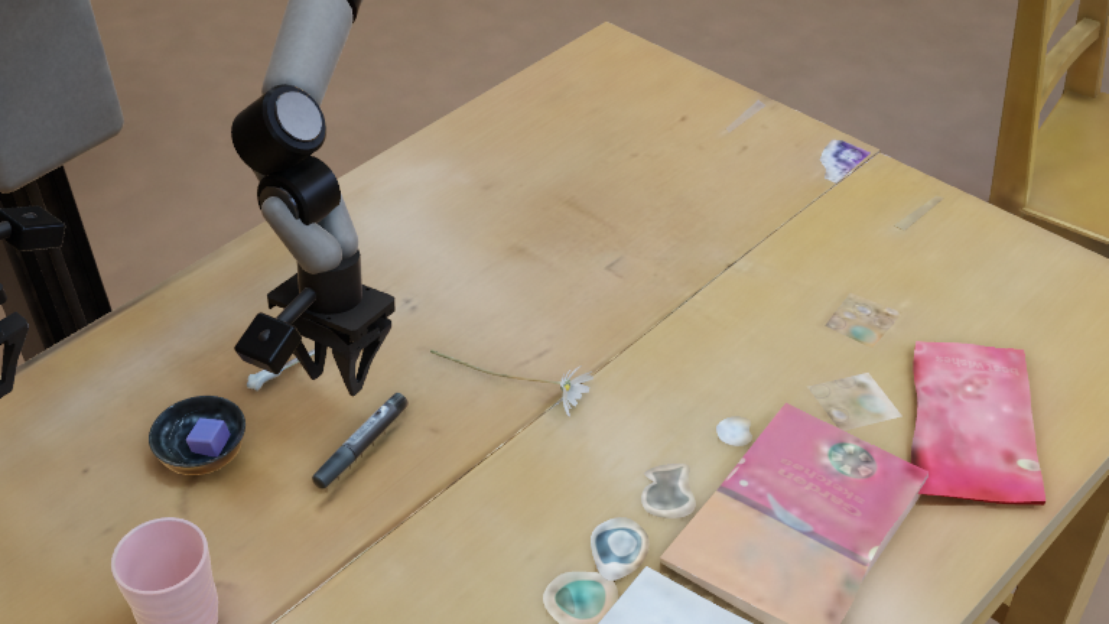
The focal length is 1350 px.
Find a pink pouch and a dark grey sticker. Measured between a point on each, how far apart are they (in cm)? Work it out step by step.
Pink pouch: at (958, 448), depth ≈ 129.7 cm
Dark grey sticker: at (667, 490), depth ≈ 127.6 cm
Difference in the image plane ≈ 28.3 cm
Depth difference = 129.7 − 127.6 = 2.1 cm
Distance = √(difference in the image plane² + depth difference²) = √(28.3² + 2.1²) = 28.4 cm
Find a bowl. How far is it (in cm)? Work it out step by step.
Pixel: (174, 436)
Edge pixels: (149, 435), (244, 435)
Apparent size = 244 − 149 = 95 px
Actual size ≈ 9.2 cm
Depth = focal length × actual size ÷ apparent size = 1350 × 9.2 ÷ 95 = 130.7 cm
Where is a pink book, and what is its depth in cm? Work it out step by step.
Pixel: (836, 507)
Edge pixels: (727, 475), (872, 566)
Apparent size = √((872 − 727)² + (566 − 475)²) = 171 px
Actual size ≈ 15.6 cm
Depth = focal length × actual size ÷ apparent size = 1350 × 15.6 ÷ 171 = 123.2 cm
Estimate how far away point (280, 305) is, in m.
1.225
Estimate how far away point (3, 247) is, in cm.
162.5
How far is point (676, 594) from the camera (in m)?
1.152
